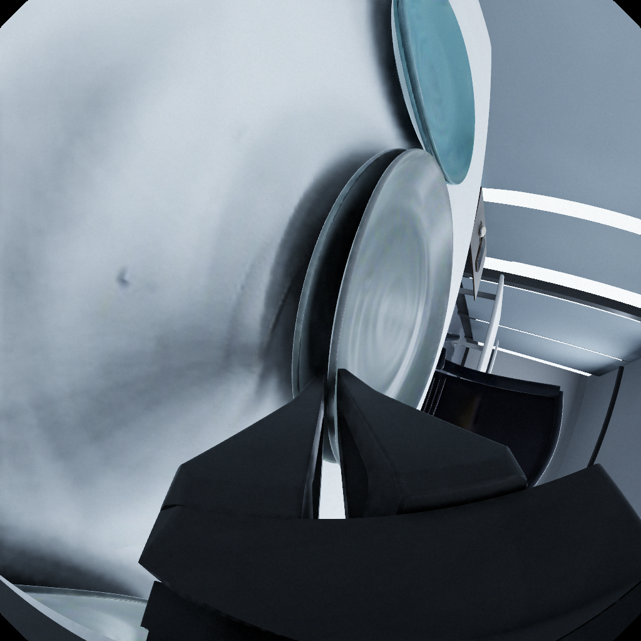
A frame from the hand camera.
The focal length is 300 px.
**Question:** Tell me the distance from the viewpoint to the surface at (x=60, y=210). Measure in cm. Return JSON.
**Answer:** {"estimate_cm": 4.7}

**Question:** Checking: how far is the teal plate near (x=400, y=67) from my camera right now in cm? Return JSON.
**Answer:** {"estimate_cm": 11.5}

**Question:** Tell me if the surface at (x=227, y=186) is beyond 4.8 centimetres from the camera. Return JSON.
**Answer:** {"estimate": true}

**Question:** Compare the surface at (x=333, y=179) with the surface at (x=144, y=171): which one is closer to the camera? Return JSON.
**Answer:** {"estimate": "surface at (x=144, y=171)"}

